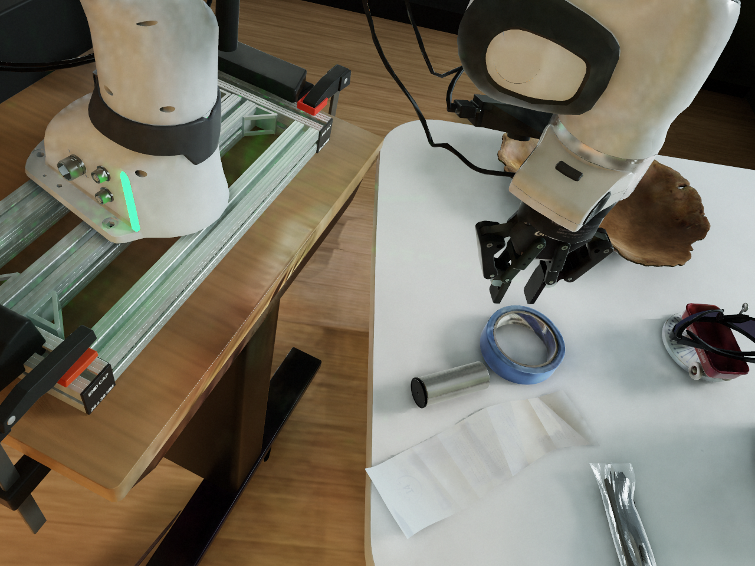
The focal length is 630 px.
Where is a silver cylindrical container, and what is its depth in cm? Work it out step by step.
Pixel: (465, 384)
Endpoints: (412, 394), (488, 375)
Size in pixels = √((488 - 412)² + (394 - 375)²) = 78 px
True size ≈ 8.7 cm
Distance from the camera = focal length × true size / size in pixels = 630 × 8.7 / 78 = 70.3 cm
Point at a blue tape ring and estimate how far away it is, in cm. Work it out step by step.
Pixel: (490, 344)
Endpoints: (487, 322), (556, 368)
Size in pixels = √((556 - 487)² + (368 - 322)²) = 83 px
True size ≈ 9.4 cm
Distance from the camera = focal length × true size / size in pixels = 630 × 9.4 / 83 = 71.3 cm
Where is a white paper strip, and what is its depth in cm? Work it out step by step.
Pixel: (504, 433)
Endpoints: (464, 419), (496, 486)
Size in pixels = √((496 - 464)² + (486 - 419)²) = 74 px
True size ≈ 7.7 cm
Distance from the camera = focal length × true size / size in pixels = 630 × 7.7 / 74 = 65.6 cm
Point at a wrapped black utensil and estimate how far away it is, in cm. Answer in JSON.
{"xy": [620, 493], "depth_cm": 64.9}
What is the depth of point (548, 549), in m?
0.619
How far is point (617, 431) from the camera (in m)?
0.718
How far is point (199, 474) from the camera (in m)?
1.191
